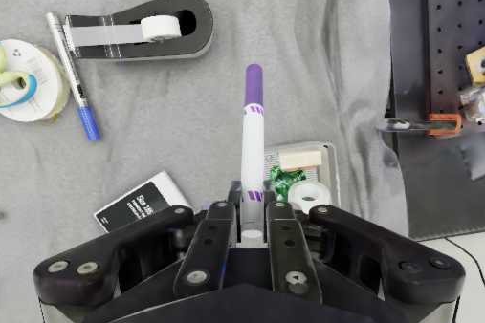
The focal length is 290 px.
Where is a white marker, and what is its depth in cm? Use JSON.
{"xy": [252, 151], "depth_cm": 17.7}
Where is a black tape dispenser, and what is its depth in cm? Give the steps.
Pixel: (99, 32)
Endpoints: (69, 49), (213, 18)
Apparent size = √((213 - 69)² + (49 - 18)²) = 147 px
Actual size ≈ 15.9 cm
Distance from the camera = focal length · actual size / apparent size = 290 · 15.9 / 147 = 31.4 cm
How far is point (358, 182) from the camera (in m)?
0.416
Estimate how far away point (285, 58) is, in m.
0.378
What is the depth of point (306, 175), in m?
0.405
